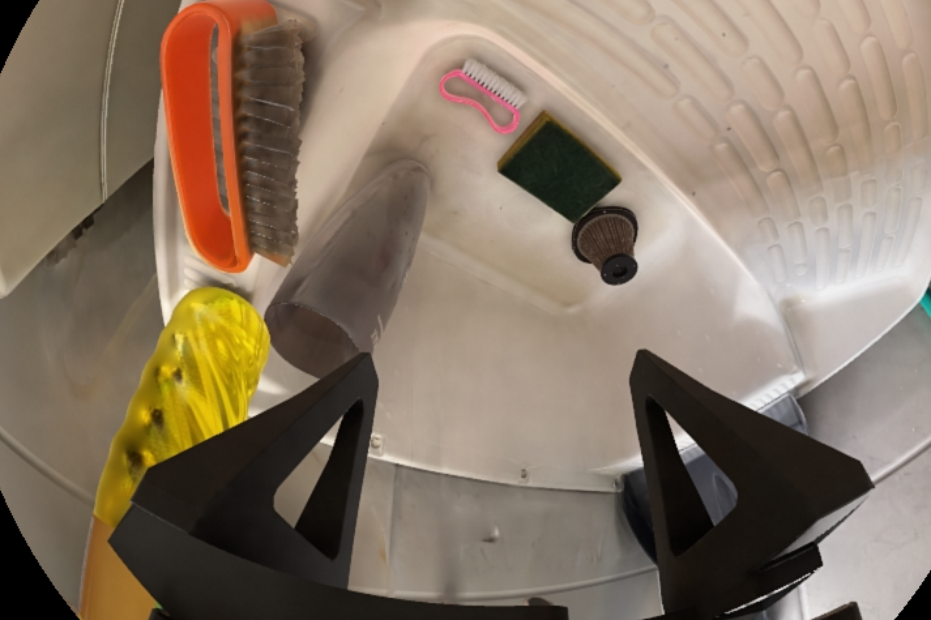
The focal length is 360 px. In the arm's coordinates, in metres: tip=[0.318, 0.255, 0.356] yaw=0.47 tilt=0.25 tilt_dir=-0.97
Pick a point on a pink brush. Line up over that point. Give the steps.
Pink brush: at (495, 82)
Where the gripper would land: (487, 93)
Gap right in the image: about 0.008 m
Gap up in the image: about 0.015 m
Image right, in the arm's axes = (cos(yaw), sin(yaw)) = (cos(0.47), sin(0.47)) = (0.892, 0.453)
Image up, in the arm's axes = (-sin(yaw), cos(yaw)) = (-0.453, 0.892)
Move = gap right * image right + gap up * image up = 0.008 * (0.892, 0.453) + 0.015 * (-0.453, 0.892) = (0.000, 0.017) m
Goal = tip + move = (0.318, 0.255) + (0.000, 0.017) = (0.318, 0.272) m
Length of the move = sqrt(0.000^2 + 0.017^2) = 0.017 m
Lined up before the move (within 0.02 m)? 0.017 < 0.02, so yes
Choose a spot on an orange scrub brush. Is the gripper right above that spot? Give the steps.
Orange scrub brush: at (260, 124)
Where the gripper would land: (487, 93)
Gap right in the image: about -0.068 m
Gap up in the image: about 0.072 m (as if seen from straight overhead; perspective puts the point's pixel below the landing spot)
Image right, in the arm's axes = (cos(yaw), sin(yaw)) = (cos(0.47), sin(0.47)) = (0.892, 0.453)
Image up, in the arm's axes = (-sin(yaw), cos(yaw)) = (-0.453, 0.892)
Move = gap right * image right + gap up * image up = -0.068 * (0.892, 0.453) + 0.072 * (-0.453, 0.892) = (-0.093, 0.033) m
Goal = tip + move = (0.318, 0.255) + (-0.093, 0.033) = (0.225, 0.288) m
Length of the move = sqrt((-0.093)^2 + 0.033^2) = 0.099 m
Lined up (within 0.02 m)? 0.099 >= 0.02, so no
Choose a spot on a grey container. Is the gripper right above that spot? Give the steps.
Grey container: at (341, 311)
Where the gripper would land: (487, 93)
Gap right in the image: about -0.105 m
Gap up in the image: about -0.077 m
Image right, in the arm's axes = (cos(yaw), sin(yaw)) = (cos(0.47), sin(0.47)) = (0.892, 0.453)
Image up, in the arm's axes = (-sin(yaw), cos(yaw)) = (-0.453, 0.892)
Move = gap right * image right + gap up * image up = -0.105 * (0.892, 0.453) + (-0.077) * (-0.453, 0.892) = (-0.059, -0.116) m
Goal = tip + move = (0.318, 0.255) + (-0.059, -0.116) = (0.259, 0.139) m
Length of the move = sqrt((-0.059)^2 + (-0.116)^2) = 0.130 m
Lined up (within 0.02 m)? 0.130 >= 0.02, so no
